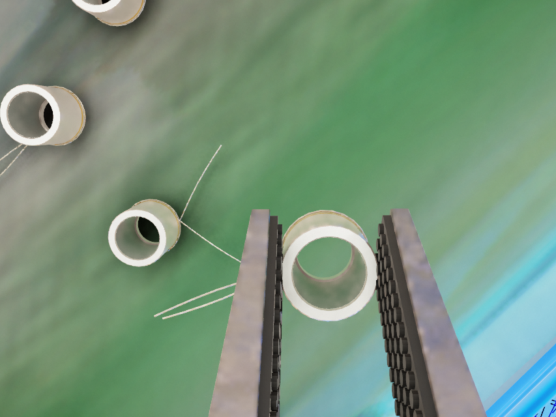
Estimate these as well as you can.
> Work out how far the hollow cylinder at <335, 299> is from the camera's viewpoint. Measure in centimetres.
14.6 cm.
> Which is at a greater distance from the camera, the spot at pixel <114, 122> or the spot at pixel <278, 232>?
The spot at pixel <114, 122>.
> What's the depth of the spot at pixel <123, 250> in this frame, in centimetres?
23.7 cm.
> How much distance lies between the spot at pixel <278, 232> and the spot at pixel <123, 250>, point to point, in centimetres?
12.5 cm.
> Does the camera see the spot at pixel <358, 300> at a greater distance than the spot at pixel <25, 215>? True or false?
False.
